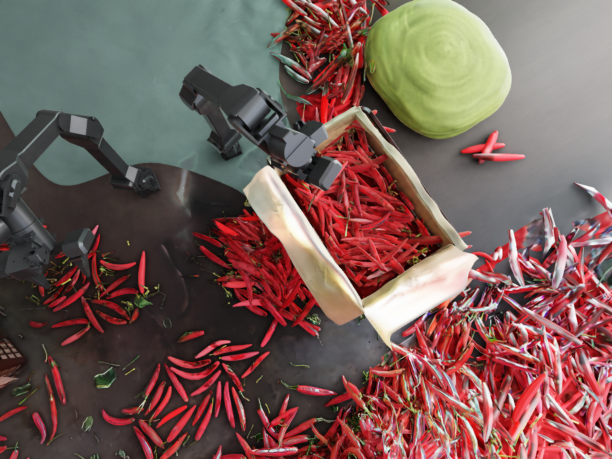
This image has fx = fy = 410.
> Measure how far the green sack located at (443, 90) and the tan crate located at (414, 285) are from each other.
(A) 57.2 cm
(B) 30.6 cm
A
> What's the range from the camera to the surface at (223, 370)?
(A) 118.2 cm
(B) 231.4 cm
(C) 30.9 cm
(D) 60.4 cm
A
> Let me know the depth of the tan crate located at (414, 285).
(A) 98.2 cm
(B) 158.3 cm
A
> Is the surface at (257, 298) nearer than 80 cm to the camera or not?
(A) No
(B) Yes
A
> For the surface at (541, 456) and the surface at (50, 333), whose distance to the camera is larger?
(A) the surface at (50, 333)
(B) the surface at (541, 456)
A
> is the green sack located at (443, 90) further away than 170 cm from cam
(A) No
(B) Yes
A
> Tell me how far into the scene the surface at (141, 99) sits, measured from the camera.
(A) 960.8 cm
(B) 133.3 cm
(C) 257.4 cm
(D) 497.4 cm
B
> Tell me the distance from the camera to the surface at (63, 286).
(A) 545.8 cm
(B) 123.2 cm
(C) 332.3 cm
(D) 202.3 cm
B
